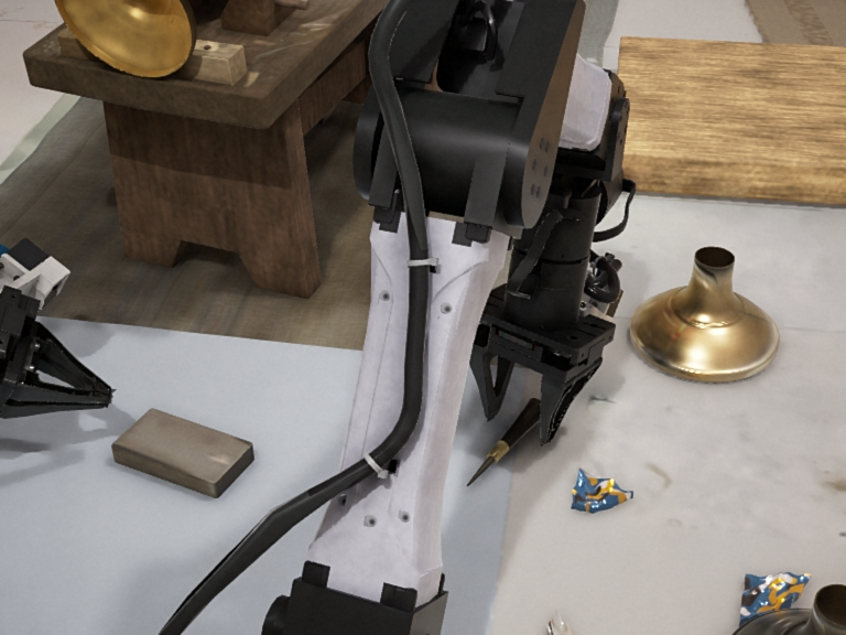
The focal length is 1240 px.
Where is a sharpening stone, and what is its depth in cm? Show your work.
Location: (187, 442)
Edge pixels: (125, 432), (242, 473)
Size in pixels = sqrt((242 - 125)^2 + (473 - 432)^2) = 124 px
Actual size ≈ 10.1 cm
Distance = focal length * actual size / size in pixels = 1240 * 10.1 / 124 = 101.0 cm
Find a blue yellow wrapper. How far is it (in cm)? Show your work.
Location: (785, 594)
Edge pixels: (741, 600), (800, 596)
Size in pixels = sqrt((800 - 741)^2 + (600 - 596)^2) = 59 px
Actual size ≈ 4.1 cm
Distance = focal length * actual size / size in pixels = 1240 * 4.1 / 59 = 86.2 cm
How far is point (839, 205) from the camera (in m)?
1.268
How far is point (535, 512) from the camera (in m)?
0.919
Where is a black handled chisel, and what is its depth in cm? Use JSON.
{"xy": [528, 422], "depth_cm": 98.2}
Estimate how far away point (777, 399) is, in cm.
101.9
